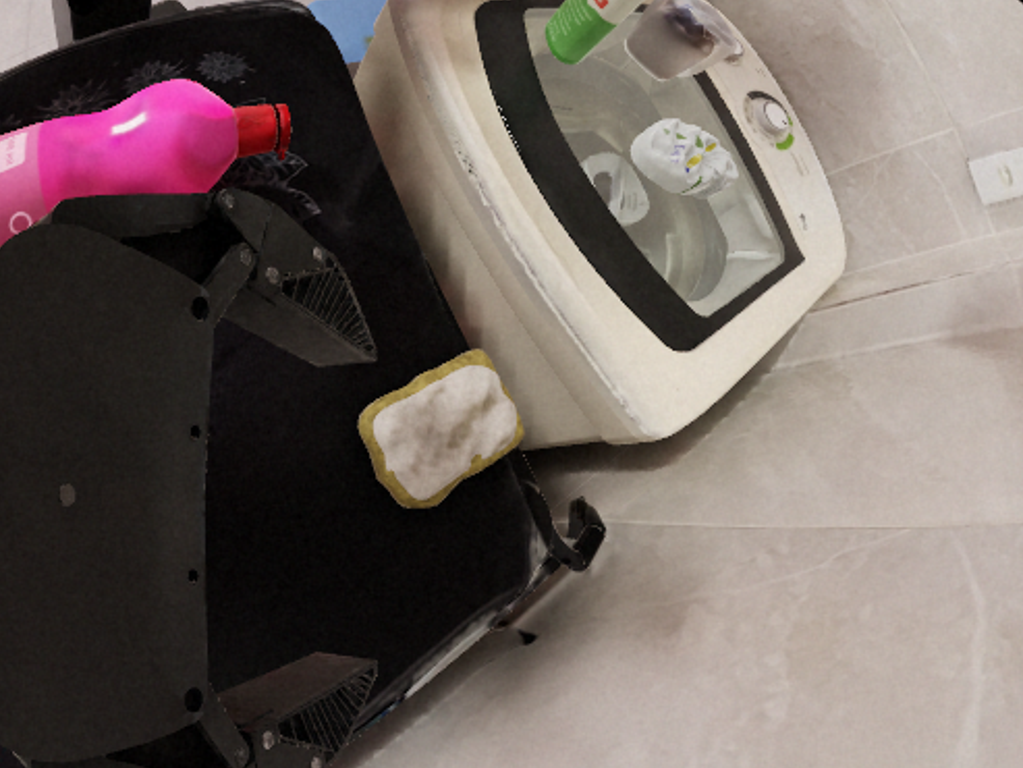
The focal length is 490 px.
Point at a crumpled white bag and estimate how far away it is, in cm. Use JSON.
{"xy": [681, 160], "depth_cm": 43.6}
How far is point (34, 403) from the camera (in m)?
0.04
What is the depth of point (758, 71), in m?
0.60
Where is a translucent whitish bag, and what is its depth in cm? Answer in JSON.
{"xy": [677, 25], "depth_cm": 40.7}
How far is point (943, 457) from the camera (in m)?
0.32
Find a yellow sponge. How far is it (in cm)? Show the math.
Location: (424, 424)
Edge pixels: (412, 382), (467, 477)
Apparent size = √((467 − 412)² + (477 − 382)²) = 110 px
Actual size ≈ 6.2 cm
Depth = focal length × actual size ÷ apparent size = 490 × 6.2 ÷ 110 = 27.6 cm
